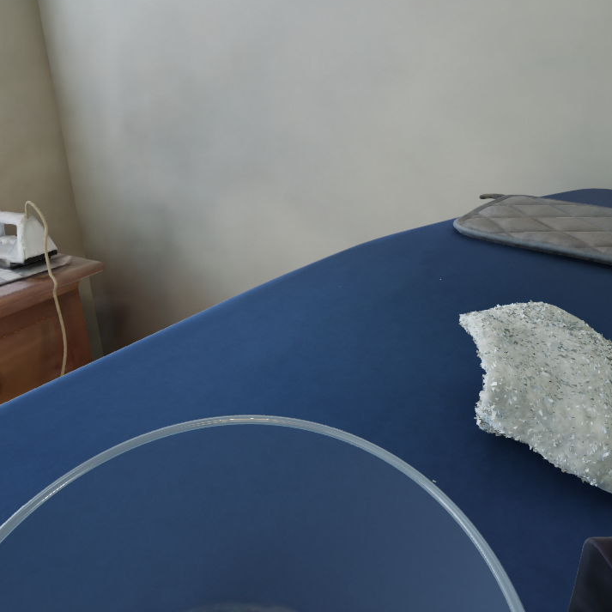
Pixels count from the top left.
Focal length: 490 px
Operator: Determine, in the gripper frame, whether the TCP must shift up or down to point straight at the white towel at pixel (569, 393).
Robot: Shift down.
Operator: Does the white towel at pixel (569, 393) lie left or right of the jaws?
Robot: Pretty sure it's right.
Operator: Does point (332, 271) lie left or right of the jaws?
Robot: Pretty sure it's right.
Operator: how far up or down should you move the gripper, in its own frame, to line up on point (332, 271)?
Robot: Go 6.8 cm down.
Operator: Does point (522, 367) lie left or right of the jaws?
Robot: Pretty sure it's right.
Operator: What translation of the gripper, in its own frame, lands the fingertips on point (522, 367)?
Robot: Shift 9.8 cm right, 3.5 cm down and 11.3 cm forward.
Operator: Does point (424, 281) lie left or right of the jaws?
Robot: Pretty sure it's right.
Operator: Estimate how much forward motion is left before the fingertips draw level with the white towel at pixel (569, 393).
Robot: Around 10.6 cm forward.
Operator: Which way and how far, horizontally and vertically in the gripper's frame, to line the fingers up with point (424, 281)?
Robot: Aligning the claw with point (424, 281) in the end effector's frame takes 11.6 cm right and 6.9 cm down.
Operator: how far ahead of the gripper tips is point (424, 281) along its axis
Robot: 31.9 cm from the fingertips.
